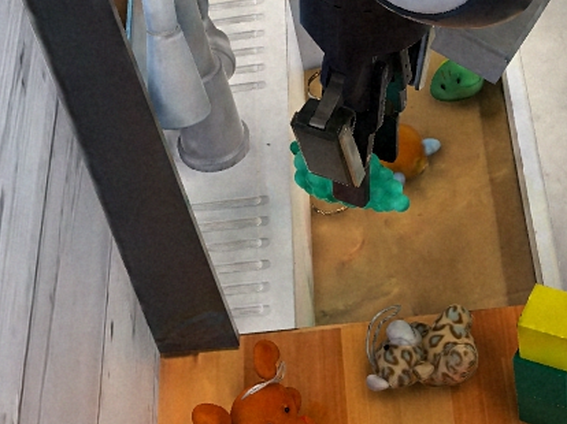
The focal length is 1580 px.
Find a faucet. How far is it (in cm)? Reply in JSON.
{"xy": [171, 11], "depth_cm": 89.9}
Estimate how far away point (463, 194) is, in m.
1.114
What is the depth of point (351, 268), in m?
1.111
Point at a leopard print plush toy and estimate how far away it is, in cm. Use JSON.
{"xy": [438, 353], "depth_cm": 89.0}
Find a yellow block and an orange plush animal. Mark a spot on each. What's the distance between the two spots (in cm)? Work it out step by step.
Yellow block: at (552, 337), depth ~ 80.9 cm
Orange plush animal: at (267, 405), depth ~ 85.2 cm
Difference across the image ~ 14.8 cm
Depth difference = 85.2 - 80.9 = 4.3 cm
Distance = sqrt(difference across the image**2 + depth difference**2) = sqrt(14.8**2 + 4.3**2) = 15.4 cm
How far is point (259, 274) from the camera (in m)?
0.996
